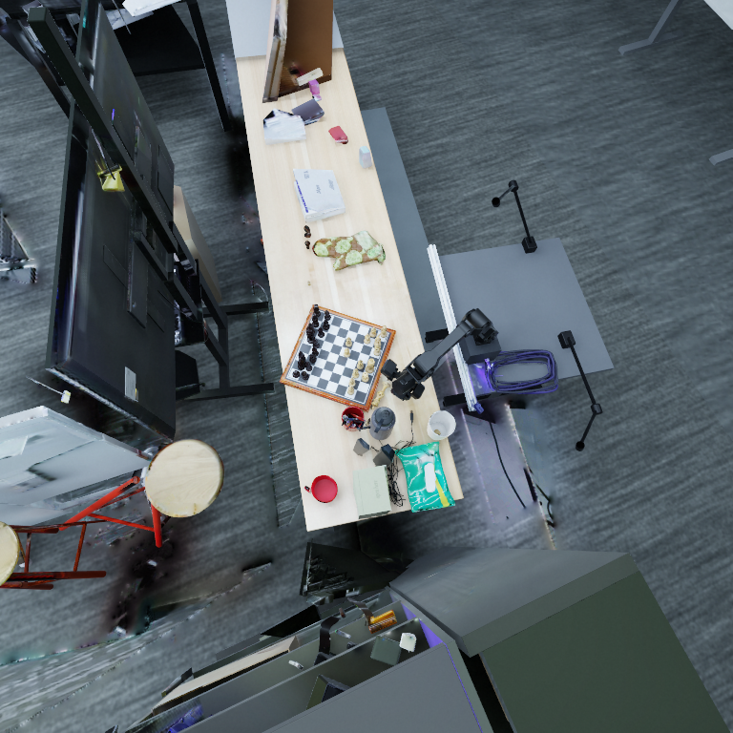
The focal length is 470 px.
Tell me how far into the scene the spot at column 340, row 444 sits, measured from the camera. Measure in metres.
1.83 m
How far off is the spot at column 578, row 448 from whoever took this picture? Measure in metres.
1.62 m
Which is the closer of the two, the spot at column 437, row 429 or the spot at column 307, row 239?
the spot at column 437, row 429
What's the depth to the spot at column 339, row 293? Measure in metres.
2.07 m
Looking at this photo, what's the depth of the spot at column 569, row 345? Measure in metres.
2.12 m
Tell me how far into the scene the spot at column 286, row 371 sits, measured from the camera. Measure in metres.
1.91 m
